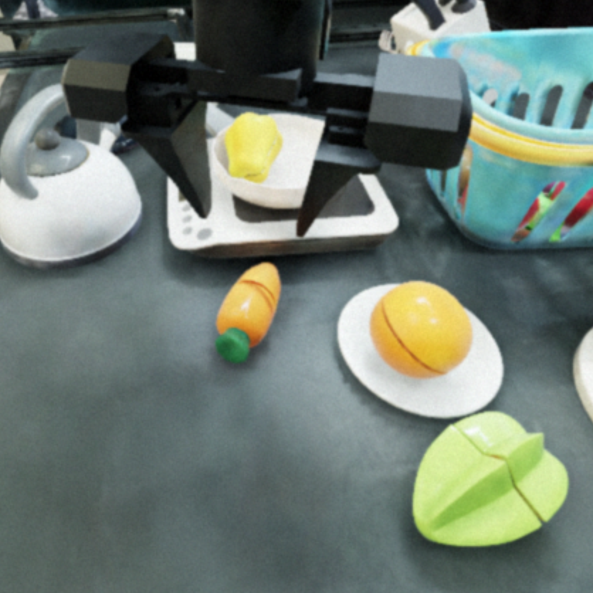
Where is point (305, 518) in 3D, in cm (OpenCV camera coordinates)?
(0.0, 10.9, 27.9)

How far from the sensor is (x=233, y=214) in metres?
0.380

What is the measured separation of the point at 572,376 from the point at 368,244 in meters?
0.150

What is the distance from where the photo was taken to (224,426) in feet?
0.996

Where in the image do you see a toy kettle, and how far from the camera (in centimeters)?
(77,212), 34.4 centimeters

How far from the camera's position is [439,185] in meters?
0.446

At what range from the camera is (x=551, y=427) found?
13.04 inches

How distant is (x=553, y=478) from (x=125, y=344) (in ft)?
0.813

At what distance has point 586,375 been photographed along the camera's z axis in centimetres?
34.6

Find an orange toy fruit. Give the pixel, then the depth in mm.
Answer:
(419, 317), 297 mm

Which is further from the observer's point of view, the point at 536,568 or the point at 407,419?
the point at 407,419

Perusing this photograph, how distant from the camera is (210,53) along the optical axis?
18.6 cm

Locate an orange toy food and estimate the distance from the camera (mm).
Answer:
[236, 312], 315 mm

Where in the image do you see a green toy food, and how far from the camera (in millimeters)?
[531, 457], 272 millimeters

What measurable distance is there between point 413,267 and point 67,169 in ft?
0.935

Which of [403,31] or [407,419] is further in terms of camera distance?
[403,31]

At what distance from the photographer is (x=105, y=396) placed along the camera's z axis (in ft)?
0.999

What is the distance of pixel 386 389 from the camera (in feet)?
1.058

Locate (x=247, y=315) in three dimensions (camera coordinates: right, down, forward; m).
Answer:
(-0.034, 0.010, 0.315)

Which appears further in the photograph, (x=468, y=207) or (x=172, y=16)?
(x=172, y=16)

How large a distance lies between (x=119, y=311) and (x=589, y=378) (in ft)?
1.002
